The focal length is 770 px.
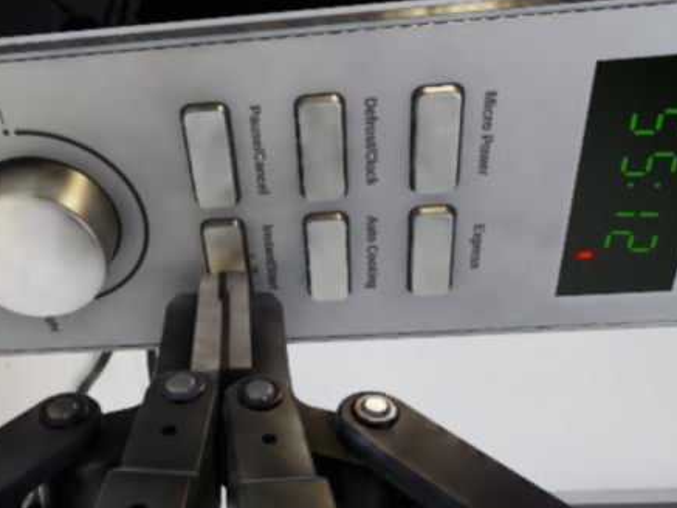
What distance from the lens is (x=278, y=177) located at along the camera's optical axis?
15.5cm

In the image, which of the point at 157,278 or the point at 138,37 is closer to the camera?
the point at 138,37

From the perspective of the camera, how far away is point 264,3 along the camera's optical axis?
5.22 inches

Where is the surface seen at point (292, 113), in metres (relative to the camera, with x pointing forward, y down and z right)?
(0.146, -0.027, -0.009)

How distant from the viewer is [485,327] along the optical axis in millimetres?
183

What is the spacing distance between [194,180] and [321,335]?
52 mm

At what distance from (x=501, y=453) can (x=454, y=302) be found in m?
0.584

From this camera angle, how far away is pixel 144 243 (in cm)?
16.3

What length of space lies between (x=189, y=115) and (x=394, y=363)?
520 millimetres

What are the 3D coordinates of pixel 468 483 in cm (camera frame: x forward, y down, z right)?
(11.1, 3.2, 1.8)

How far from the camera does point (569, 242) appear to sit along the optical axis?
16.8 centimetres

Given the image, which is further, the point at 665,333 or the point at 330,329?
the point at 665,333

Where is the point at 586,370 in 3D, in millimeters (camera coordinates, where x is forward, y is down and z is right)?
(659, 95, 199)

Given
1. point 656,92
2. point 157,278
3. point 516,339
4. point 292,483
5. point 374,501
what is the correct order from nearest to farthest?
point 292,483, point 374,501, point 656,92, point 157,278, point 516,339

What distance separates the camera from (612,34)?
0.462 ft

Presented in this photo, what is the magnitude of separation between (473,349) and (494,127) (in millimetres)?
504

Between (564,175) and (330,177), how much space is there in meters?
0.046

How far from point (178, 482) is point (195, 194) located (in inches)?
2.79

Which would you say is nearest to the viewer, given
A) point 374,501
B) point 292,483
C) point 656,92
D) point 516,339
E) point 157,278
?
point 292,483

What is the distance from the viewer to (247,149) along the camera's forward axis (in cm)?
15.0

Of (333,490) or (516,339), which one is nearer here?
(333,490)

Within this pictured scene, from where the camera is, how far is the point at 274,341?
148 mm

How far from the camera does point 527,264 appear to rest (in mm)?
172
